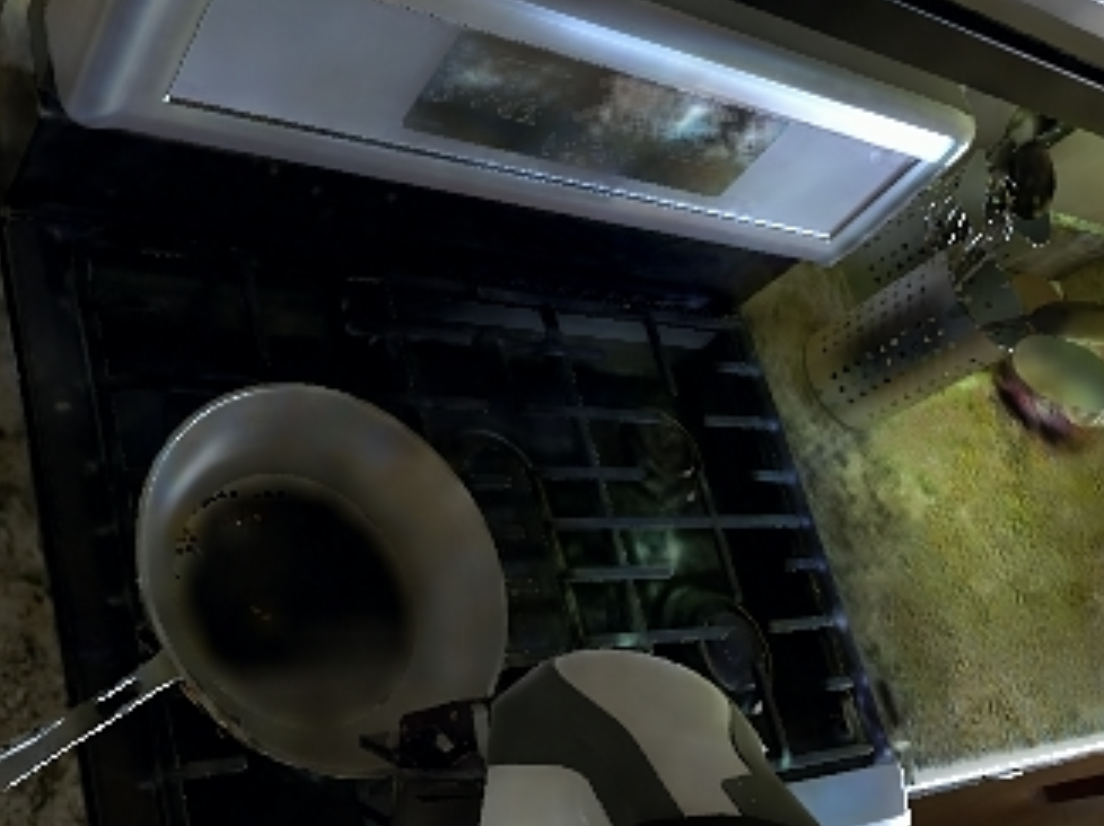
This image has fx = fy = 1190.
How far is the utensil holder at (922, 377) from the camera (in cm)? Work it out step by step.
True size ≈ 11.7 cm
Edge pixels: (881, 291), (944, 388)
Apparent size = √((944 - 881)² + (388 - 291)²) = 116 px
Depth = focal length · true size / apparent size = 1190 · 11.7 / 116 = 120.0 cm
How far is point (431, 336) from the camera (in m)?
0.959
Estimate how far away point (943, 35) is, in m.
0.451
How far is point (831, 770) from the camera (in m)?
1.072
